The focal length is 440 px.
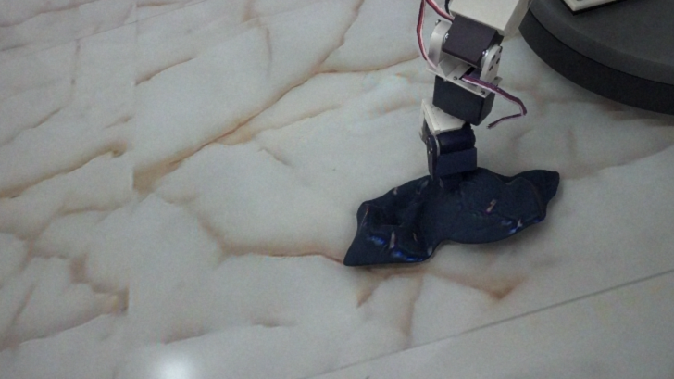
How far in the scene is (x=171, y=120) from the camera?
1.879 ft

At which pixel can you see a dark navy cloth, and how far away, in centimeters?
[485,214], 38.0 centimeters

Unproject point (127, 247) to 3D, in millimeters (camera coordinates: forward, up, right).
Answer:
(479, -64, -229)

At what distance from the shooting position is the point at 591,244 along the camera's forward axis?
0.395 m

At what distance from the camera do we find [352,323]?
394 mm

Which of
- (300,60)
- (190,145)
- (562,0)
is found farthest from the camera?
(300,60)

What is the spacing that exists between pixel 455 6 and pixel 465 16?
0.010 metres

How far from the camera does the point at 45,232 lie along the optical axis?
1.673ft

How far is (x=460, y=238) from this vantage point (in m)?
0.389

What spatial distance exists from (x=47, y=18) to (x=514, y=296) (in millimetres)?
850

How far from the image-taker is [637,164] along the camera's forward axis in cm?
42.8

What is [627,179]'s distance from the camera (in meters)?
0.421

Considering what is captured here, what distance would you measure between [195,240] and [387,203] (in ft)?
0.681

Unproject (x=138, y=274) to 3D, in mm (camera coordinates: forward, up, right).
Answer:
(459, -89, -207)

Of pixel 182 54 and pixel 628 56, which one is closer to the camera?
pixel 628 56

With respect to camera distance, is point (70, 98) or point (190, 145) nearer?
point (190, 145)

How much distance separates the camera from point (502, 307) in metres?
0.380

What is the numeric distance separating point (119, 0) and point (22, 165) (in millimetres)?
343
